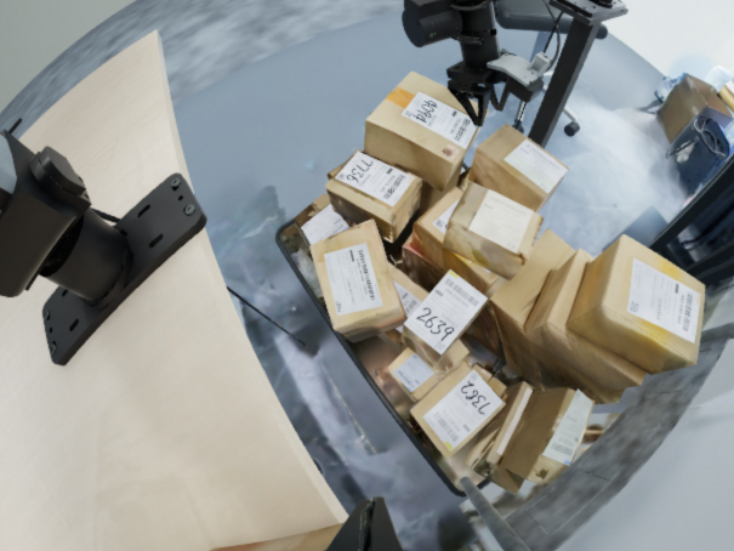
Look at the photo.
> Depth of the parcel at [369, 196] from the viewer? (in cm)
It's 58.0 cm away.
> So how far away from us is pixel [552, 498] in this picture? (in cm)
Pixel [552, 498] sits about 34.9 cm away.
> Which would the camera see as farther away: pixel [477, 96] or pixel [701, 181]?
Pixel [701, 181] is further away.
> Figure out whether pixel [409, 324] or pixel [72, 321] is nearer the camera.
Pretty sure it's pixel [72, 321].
